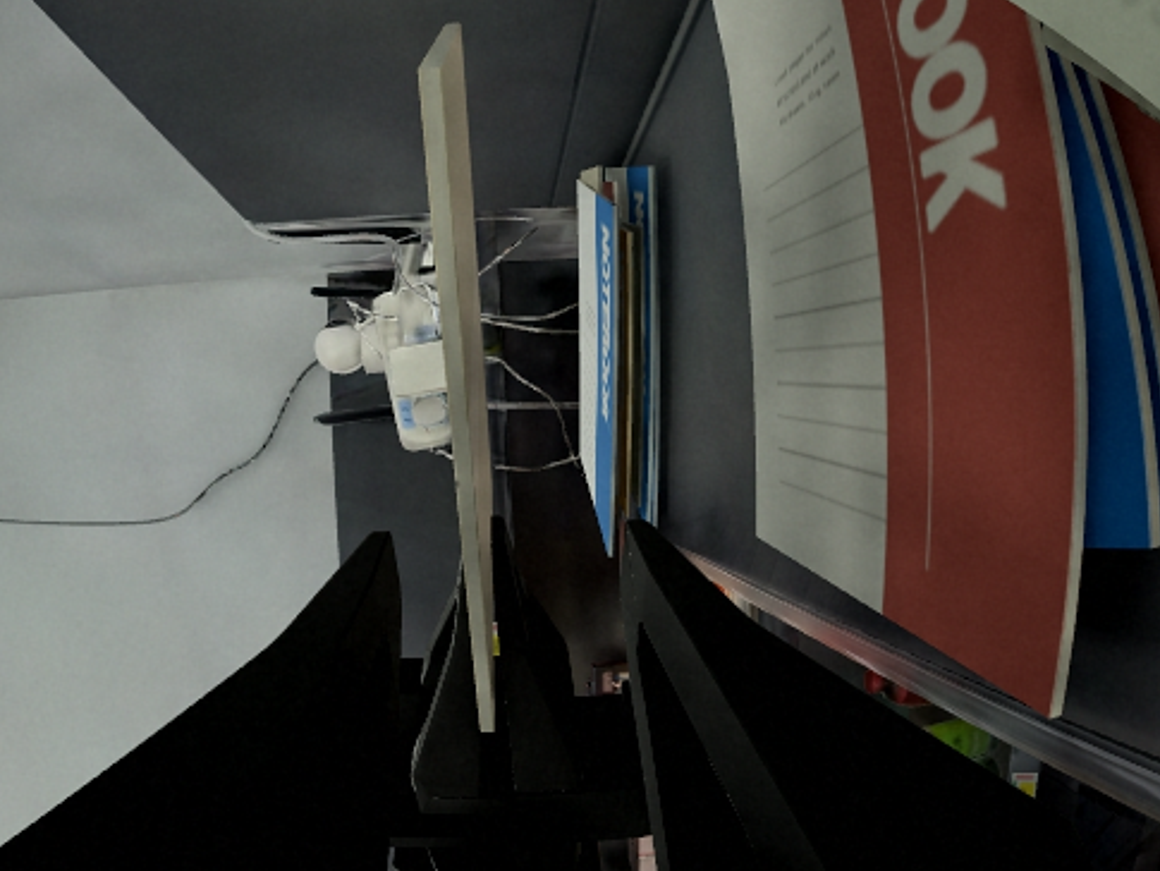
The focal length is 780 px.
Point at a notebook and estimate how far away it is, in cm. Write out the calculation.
Pixel: (627, 309)
Endpoints: (625, 230), (625, 516)
Size in the image = 516 - 230 = 286 px
True size: about 19.8 cm
Depth = focal length * true size / size in the image = 780 * 19.8 / 286 = 54.0 cm
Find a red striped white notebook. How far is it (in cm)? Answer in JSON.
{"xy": [960, 257], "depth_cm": 13.6}
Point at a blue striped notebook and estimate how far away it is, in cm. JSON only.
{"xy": [1122, 498], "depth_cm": 9.4}
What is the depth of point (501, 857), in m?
0.209
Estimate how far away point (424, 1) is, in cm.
39.1
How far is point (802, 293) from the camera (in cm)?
22.4
